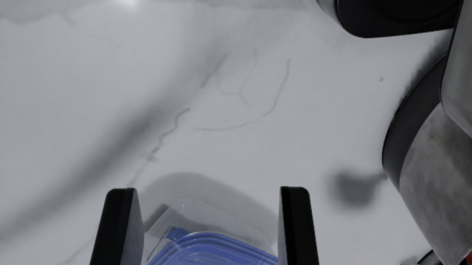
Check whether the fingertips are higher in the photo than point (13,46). no
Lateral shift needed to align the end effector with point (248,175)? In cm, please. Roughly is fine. right by 2
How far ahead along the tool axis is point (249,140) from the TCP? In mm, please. 258
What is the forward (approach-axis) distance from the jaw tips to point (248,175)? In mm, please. 250
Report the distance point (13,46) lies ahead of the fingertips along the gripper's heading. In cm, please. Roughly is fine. 23
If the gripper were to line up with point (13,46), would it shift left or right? left
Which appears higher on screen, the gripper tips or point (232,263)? the gripper tips
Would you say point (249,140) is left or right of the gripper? right
